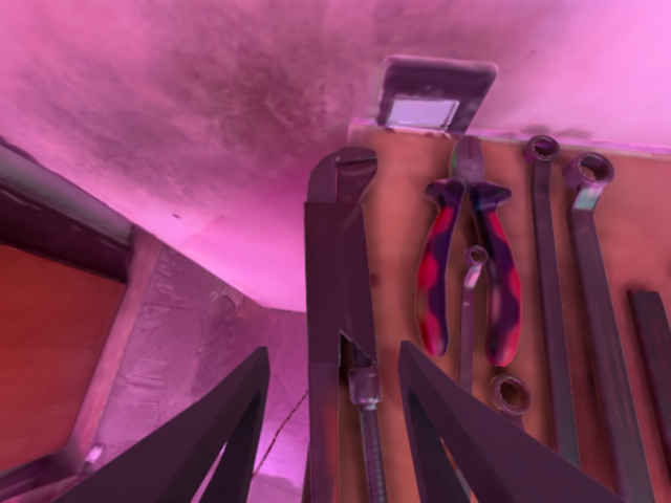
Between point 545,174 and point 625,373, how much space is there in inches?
4.99

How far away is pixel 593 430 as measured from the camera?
160 millimetres

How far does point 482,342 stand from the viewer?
0.18 m

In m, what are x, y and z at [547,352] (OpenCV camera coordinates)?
(0.120, 0.057, 0.168)

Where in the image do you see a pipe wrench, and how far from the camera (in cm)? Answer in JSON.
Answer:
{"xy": [330, 222], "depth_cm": 18.3}

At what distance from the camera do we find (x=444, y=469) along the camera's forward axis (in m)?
0.08

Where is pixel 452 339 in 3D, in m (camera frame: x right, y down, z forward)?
(0.069, 0.052, 0.176)

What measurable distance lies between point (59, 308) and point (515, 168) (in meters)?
1.57

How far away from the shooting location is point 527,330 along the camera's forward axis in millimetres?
178

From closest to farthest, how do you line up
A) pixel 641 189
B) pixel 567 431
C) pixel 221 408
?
pixel 221 408, pixel 567 431, pixel 641 189

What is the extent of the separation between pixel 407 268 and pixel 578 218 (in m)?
0.12

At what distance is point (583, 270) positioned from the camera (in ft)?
0.59

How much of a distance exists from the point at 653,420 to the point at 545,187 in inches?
5.71

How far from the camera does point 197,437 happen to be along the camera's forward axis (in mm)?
60

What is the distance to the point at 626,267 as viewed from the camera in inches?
7.48

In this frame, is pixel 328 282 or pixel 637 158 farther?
pixel 637 158

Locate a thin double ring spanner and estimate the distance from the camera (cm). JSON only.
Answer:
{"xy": [473, 268], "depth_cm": 17.7}

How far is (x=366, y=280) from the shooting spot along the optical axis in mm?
171

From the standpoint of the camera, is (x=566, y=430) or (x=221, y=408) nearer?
(x=221, y=408)
